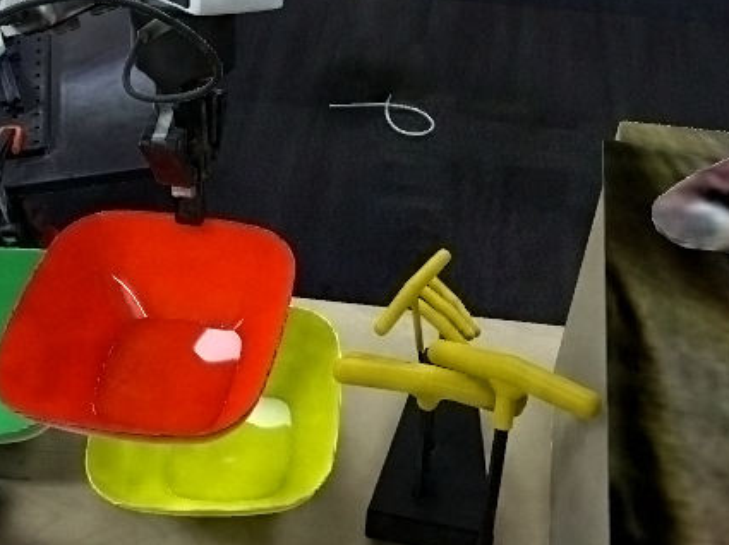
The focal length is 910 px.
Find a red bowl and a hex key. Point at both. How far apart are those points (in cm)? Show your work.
Red bowl: at (170, 314), depth ~ 75.8 cm
Hex key: at (534, 383), depth ~ 57.0 cm
Offset across the image ~ 27.9 cm
Depth offset = 75.8 - 57.0 = 18.8 cm
Distance = sqrt(offset across the image**2 + depth offset**2) = sqrt(27.9**2 + 18.8**2) = 33.6 cm
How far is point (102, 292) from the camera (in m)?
0.742
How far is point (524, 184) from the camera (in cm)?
229.7
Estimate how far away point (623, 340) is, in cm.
50.1
